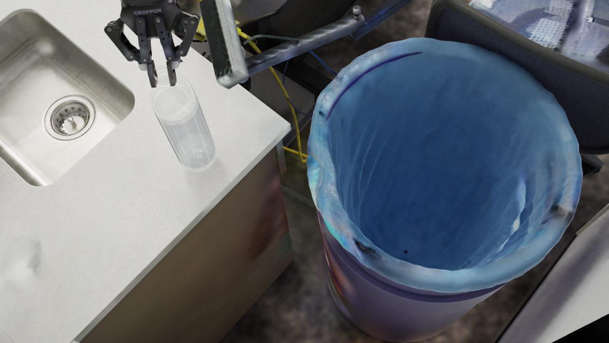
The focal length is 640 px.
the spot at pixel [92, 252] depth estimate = 3.8 feet
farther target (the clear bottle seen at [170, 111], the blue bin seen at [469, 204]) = The blue bin
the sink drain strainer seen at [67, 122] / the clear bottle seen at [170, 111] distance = 2.0 feet
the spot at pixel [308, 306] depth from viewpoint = 6.4 feet
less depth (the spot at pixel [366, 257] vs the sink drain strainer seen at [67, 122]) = The spot at pixel [366, 257]
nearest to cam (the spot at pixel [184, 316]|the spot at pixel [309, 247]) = The spot at pixel [184, 316]
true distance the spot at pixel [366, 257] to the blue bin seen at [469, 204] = 2.0 feet
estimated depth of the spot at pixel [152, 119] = 4.1 feet
